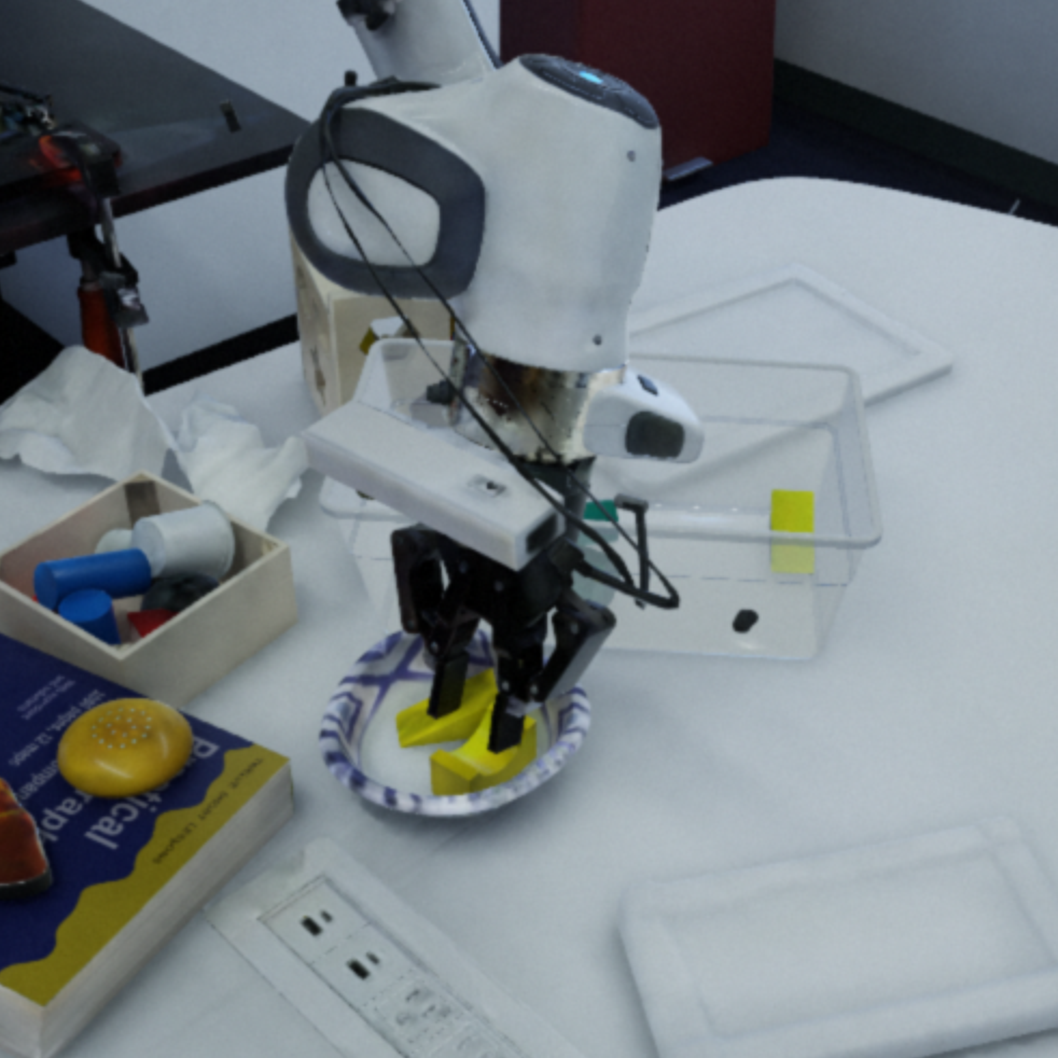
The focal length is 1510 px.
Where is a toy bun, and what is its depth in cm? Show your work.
Position in the image: (145, 731)
Edge pixels: (58, 748), (191, 748)
Size in pixels = 191 - 58 = 133 px
Actual size ~ 6.7 cm
Depth = focal length * actual size / size in pixels = 1510 * 6.7 / 133 = 76.1 cm
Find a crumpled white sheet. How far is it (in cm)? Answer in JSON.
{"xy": [108, 401], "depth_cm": 108.2}
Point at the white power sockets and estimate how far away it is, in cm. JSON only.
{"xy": [395, 970], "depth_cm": 75.7}
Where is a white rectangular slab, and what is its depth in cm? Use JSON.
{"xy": [785, 955], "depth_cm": 75.7}
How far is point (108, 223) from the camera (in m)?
1.08
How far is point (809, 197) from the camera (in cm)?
150.9
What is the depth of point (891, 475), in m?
1.13
